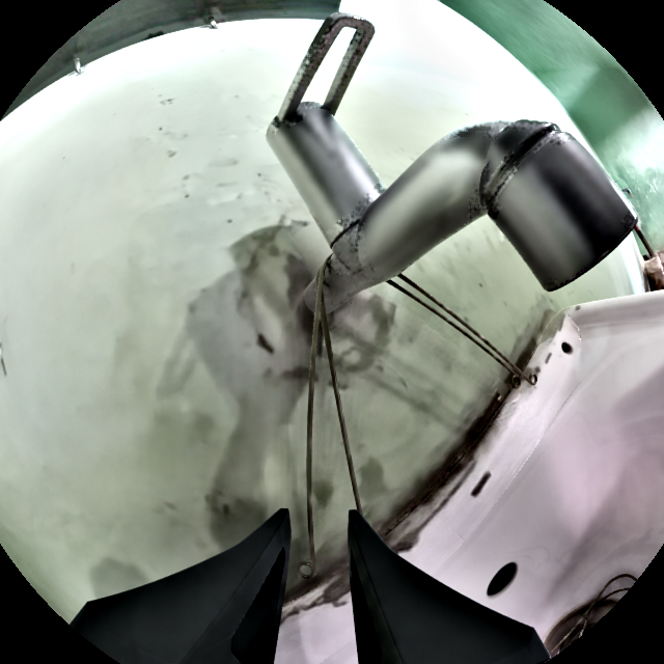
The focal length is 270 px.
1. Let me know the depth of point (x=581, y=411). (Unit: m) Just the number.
0.117
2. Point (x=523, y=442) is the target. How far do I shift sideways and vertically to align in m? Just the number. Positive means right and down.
(0.115, -0.002)
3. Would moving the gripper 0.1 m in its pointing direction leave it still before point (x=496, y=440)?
no
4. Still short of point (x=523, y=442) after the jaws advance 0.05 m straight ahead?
no
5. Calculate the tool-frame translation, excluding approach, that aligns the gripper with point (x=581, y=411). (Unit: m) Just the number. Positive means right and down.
(0.165, -0.015)
